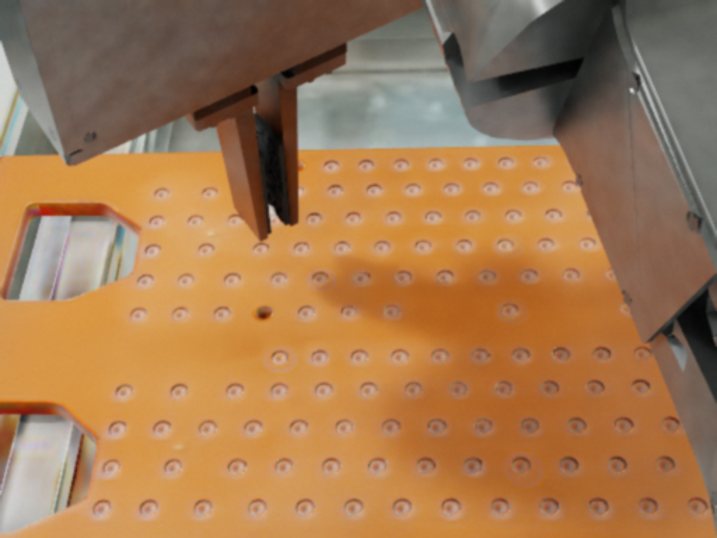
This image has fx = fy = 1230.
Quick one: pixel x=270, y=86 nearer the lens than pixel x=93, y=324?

yes

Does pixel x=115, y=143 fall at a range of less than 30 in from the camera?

yes

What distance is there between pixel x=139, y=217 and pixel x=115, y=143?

Around 6.6 in, point to point.

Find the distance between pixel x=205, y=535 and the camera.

Approximately 18.6 in.

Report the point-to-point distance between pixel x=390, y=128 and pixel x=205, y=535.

roughly 17.7 in

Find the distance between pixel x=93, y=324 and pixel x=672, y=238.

Looks like 15.1 in.

